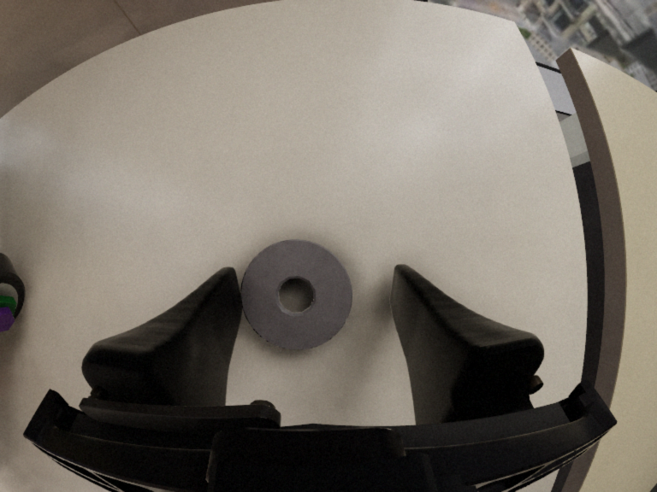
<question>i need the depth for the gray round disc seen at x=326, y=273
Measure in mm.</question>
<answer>Approximately 116 mm.</answer>
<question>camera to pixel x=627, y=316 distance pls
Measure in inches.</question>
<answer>I'd estimate 5.2 in.</answer>
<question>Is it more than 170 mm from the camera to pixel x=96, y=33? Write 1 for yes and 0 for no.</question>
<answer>1</answer>
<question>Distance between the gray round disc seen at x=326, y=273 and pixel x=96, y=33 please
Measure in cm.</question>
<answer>83.2 cm or so.</answer>
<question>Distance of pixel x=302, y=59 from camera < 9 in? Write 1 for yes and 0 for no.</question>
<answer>1</answer>
